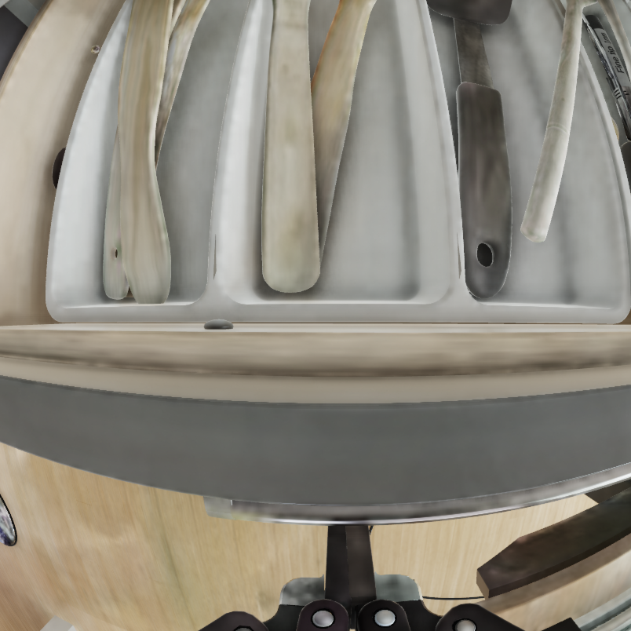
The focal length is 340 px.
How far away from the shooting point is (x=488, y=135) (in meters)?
0.141

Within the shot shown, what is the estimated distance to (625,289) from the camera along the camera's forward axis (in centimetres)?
11.0

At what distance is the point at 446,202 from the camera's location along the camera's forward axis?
120mm

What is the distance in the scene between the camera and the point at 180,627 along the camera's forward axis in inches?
37.05

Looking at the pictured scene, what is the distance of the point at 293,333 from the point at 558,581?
29.2 centimetres

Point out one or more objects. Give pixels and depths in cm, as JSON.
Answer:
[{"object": "wooden utensil", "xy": [326, 108], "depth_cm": 14.4}, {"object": "pale wooden spoon", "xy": [572, 41], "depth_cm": 10.0}]

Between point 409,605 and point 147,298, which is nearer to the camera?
point 409,605

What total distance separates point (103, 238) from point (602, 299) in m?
0.271

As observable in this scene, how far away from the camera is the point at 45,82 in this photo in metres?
0.124

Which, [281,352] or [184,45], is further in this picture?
[184,45]

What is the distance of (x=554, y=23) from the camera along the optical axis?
0.116m

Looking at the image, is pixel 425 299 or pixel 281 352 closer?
pixel 281 352

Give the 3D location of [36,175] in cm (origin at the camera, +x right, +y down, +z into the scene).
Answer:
(-16.5, -8.2, 14.0)

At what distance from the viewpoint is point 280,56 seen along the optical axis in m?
0.135

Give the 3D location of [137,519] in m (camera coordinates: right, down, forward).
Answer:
(-0.658, 0.726, 0.953)

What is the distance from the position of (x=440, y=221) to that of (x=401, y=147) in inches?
2.42

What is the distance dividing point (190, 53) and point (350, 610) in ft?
0.959

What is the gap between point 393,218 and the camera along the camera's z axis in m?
0.161
